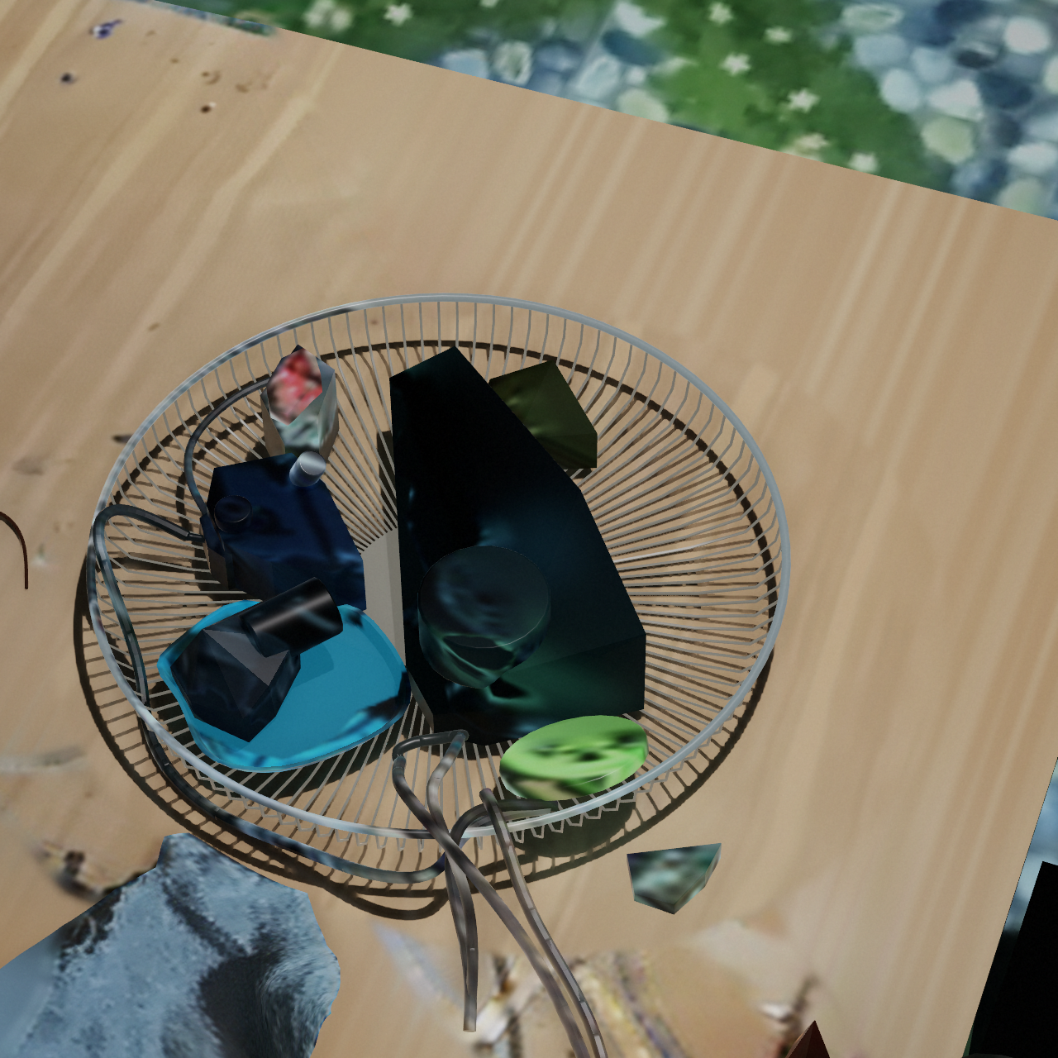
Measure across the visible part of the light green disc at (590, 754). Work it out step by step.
True span: about 6.8 cm
Endpoints: (499, 773), (648, 743)
Span in the image = sqrt((648 - 499)^2 + (773 - 743)^2) = 152 px
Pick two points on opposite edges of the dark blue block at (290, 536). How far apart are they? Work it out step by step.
True span: about 7.0 cm
Endpoints: (203, 548), (347, 529)
Span in the image = sqrt((347 - 203)^2 + (548 - 529)^2) = 145 px
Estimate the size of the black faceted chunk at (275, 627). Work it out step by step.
True span: about 8.3 cm
Endpoints: (199, 719), (317, 578)
Span in the image = sqrt((317 - 199)^2 + (719 - 578)^2) = 184 px
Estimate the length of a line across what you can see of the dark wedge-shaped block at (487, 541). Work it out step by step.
True span: about 9.6 cm
Endpoints: (400, 562), (593, 517)
Span in the image = sqrt((593 - 400)^2 + (562 - 517)^2) = 198 px
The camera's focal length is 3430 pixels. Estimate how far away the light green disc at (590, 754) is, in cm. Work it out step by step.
Distance = focal length * true span / span in the image = 3430 * 6.8 / 152 = 153.4 cm
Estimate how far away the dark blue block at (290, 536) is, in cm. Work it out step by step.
Distance = focal length * true span / span in the image = 3430 * 7.0 / 145 = 165.6 cm
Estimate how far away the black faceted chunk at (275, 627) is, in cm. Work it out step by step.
Distance = focal length * true span / span in the image = 3430 * 8.3 / 184 = 154.7 cm
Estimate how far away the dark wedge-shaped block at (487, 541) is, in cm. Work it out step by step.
Distance = focal length * true span / span in the image = 3430 * 9.6 / 198 = 166.3 cm
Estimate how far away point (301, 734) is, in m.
1.56
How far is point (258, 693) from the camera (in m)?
1.54
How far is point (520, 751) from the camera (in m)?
1.54
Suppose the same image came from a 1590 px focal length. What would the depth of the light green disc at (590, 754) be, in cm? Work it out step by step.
Distance = focal length * true span / span in the image = 1590 * 6.8 / 152 = 71.1 cm
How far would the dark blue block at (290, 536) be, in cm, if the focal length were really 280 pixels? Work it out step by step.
Distance = focal length * true span / span in the image = 280 * 7.0 / 145 = 13.5 cm
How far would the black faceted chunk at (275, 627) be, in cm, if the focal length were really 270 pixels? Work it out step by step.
Distance = focal length * true span / span in the image = 270 * 8.3 / 184 = 12.2 cm
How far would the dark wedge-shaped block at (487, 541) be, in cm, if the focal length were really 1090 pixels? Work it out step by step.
Distance = focal length * true span / span in the image = 1090 * 9.6 / 198 = 52.8 cm
